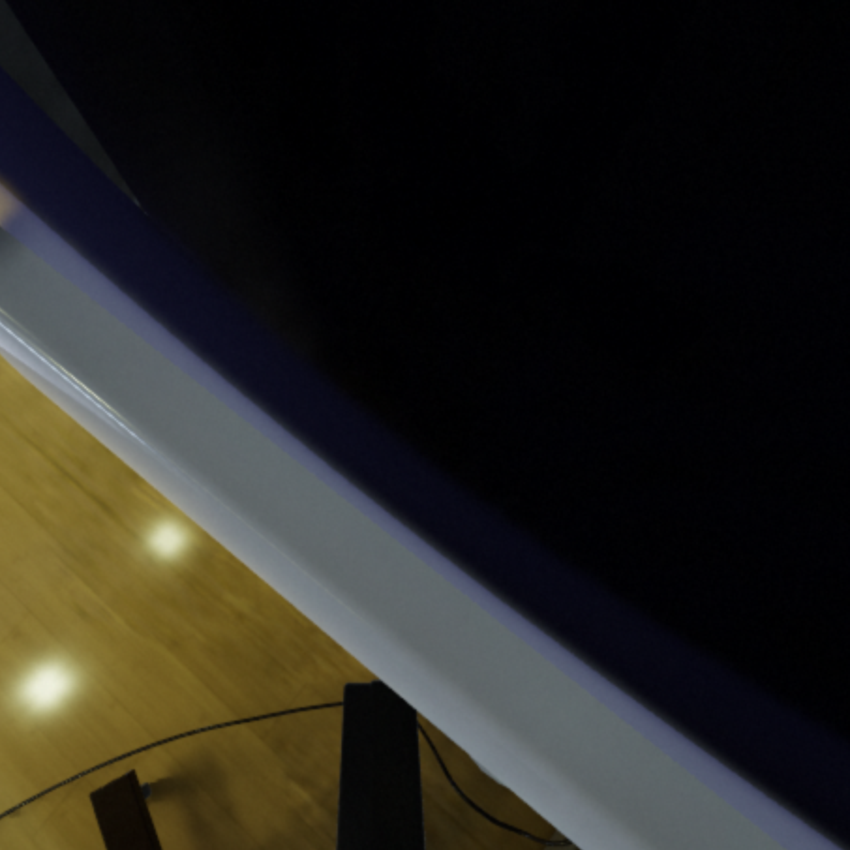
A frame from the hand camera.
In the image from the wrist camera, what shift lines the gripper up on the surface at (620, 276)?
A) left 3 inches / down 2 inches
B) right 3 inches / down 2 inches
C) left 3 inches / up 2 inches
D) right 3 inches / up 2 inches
D
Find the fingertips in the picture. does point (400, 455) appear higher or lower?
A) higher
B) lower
A
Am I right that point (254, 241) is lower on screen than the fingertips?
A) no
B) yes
A
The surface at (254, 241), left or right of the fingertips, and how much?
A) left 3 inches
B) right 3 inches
A
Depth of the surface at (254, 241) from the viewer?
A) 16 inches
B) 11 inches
A
